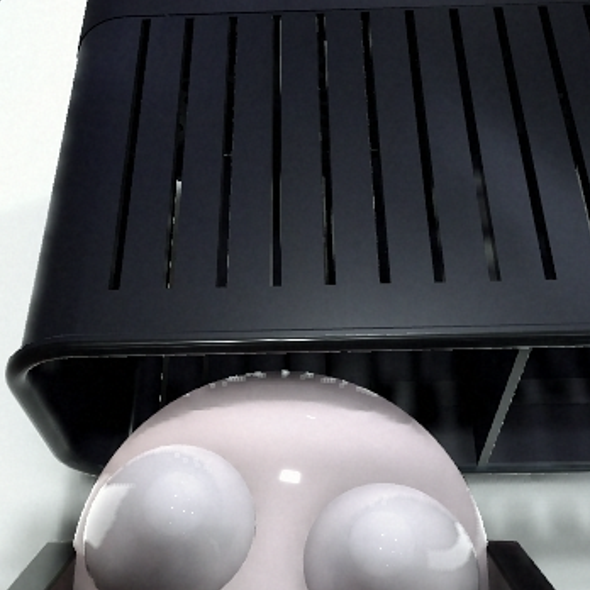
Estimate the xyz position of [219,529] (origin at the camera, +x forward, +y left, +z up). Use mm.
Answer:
(139, 12, -36)

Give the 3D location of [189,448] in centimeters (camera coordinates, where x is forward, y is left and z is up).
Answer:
(15.4, 1.8, -2.6)

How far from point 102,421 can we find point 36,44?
182 mm

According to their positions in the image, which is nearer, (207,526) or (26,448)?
(207,526)

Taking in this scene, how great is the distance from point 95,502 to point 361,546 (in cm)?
4.9

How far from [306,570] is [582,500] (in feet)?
0.301

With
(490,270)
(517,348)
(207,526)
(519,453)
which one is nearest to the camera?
(207,526)

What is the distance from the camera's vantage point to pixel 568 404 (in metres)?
0.211

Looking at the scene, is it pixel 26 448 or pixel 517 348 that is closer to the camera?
pixel 517 348

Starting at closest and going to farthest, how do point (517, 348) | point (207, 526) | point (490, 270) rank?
point (207, 526) → point (517, 348) → point (490, 270)

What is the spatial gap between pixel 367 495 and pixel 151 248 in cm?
6.2

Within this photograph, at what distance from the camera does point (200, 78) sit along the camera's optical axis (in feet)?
0.638

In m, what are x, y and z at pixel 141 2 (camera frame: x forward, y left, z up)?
(0.208, 0.035, 0.067)

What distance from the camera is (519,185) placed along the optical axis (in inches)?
6.88

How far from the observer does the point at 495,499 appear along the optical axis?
20.9cm

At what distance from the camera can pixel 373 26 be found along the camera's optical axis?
0.202 metres

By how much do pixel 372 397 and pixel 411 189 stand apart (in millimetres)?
41

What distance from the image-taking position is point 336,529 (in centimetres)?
13.9

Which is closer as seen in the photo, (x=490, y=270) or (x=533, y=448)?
(x=490, y=270)

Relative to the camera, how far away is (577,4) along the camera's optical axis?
0.203 m

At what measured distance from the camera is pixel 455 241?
0.168m

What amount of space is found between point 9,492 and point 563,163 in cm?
14.7

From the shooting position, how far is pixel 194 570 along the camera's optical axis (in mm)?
139
